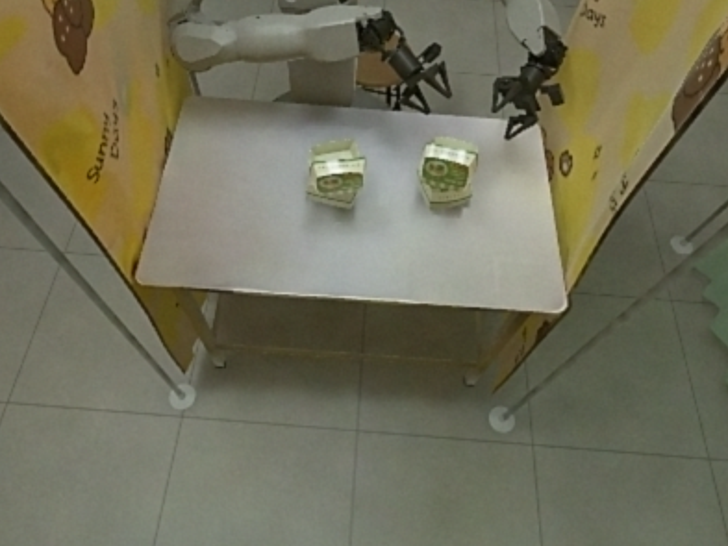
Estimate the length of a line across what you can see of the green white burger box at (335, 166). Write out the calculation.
True span ≈ 12.4 cm
Opposite edges: (309, 170), (366, 163)
Span in the image = sqrt((366 - 309)^2 + (170 - 163)^2) = 57 px
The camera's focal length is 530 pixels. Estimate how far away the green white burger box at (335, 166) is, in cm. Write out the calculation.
Depth = focal length * true span / span in the image = 530 * 12.4 / 57 = 115.3 cm
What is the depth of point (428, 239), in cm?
132.1
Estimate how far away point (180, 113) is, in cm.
149.2
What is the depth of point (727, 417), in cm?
188.6
